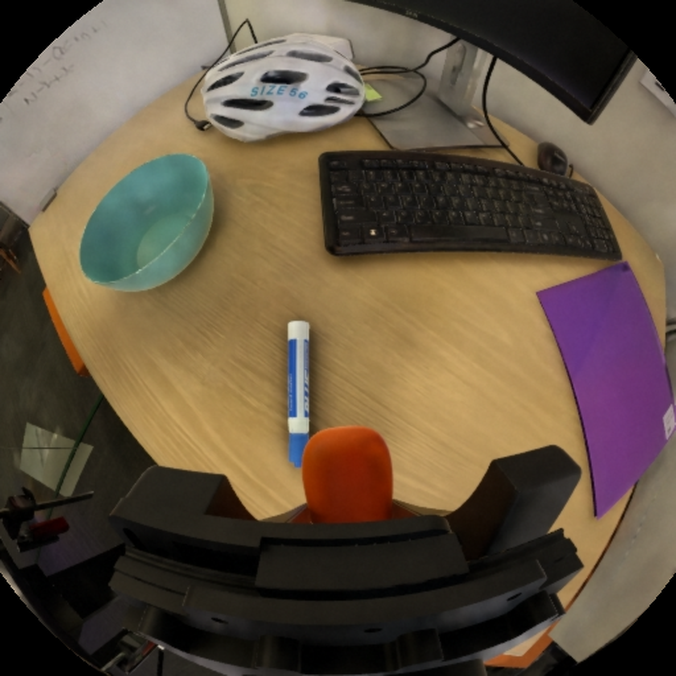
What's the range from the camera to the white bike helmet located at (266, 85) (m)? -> 0.240
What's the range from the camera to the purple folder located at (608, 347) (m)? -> 0.235
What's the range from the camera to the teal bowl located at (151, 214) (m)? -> 0.286
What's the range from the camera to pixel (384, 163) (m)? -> 0.272
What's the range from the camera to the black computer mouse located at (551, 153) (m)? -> 0.288
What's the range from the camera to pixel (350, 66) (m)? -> 0.267
